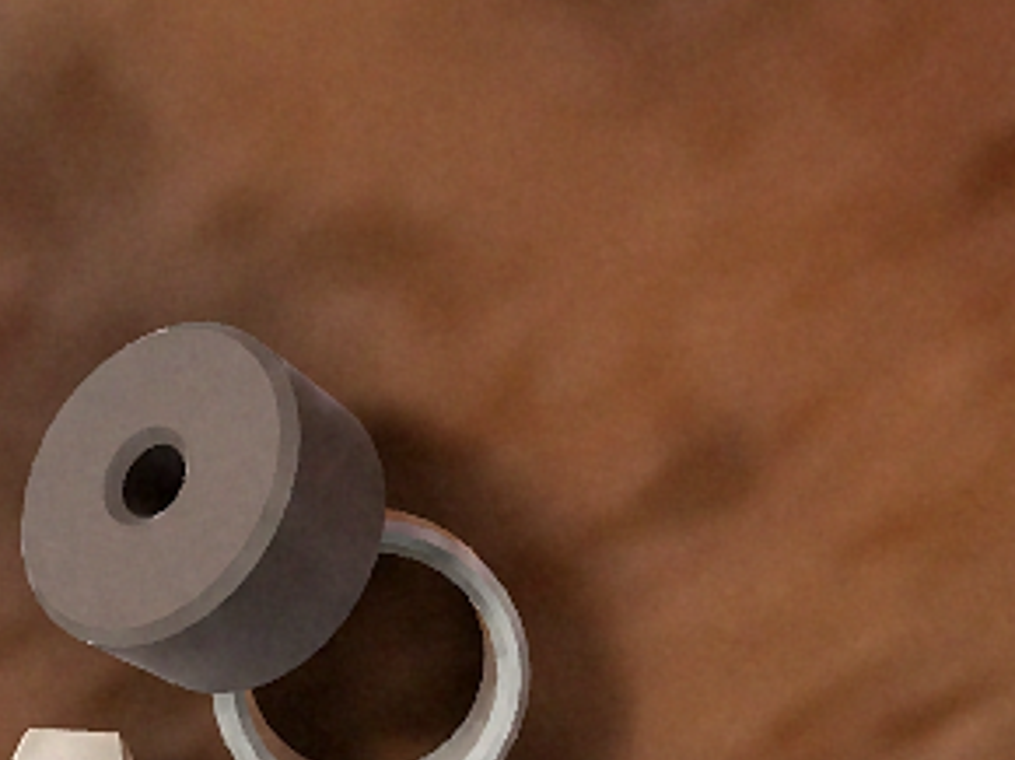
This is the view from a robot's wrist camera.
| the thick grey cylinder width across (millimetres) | 19 |
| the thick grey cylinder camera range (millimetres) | 79 |
